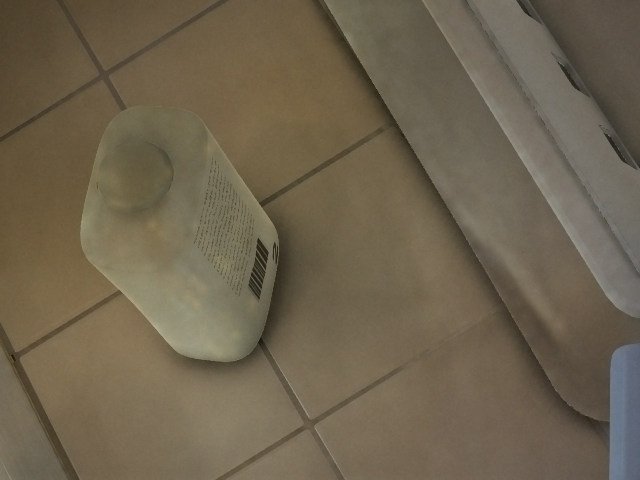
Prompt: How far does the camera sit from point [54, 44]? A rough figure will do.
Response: 103 centimetres.

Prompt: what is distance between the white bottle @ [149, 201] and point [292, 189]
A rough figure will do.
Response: 16 centimetres.

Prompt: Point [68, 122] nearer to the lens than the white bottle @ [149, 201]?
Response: No.

